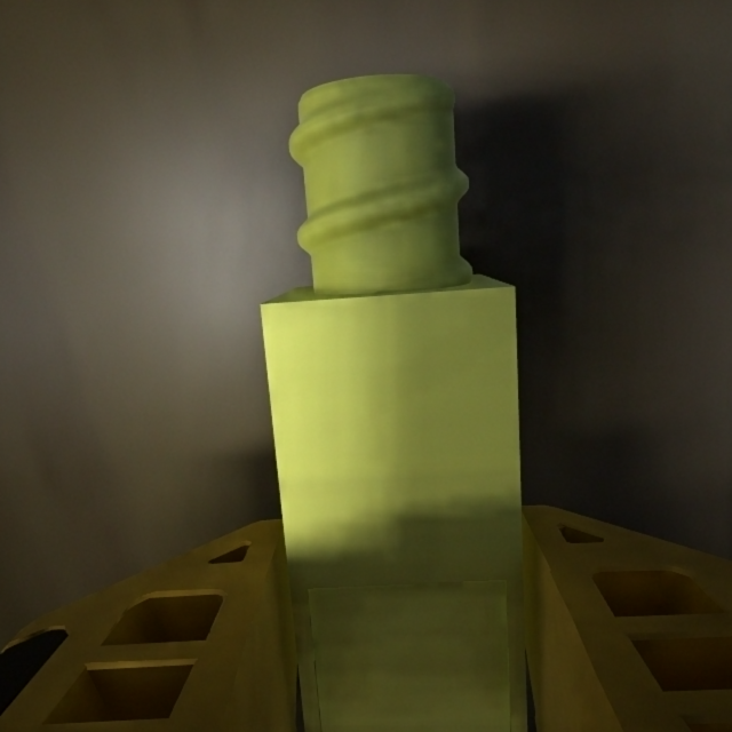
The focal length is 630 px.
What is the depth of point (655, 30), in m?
0.11
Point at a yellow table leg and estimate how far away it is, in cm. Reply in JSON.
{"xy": [418, 603], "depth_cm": 8.1}
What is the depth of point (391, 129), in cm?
7.4
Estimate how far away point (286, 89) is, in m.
0.11
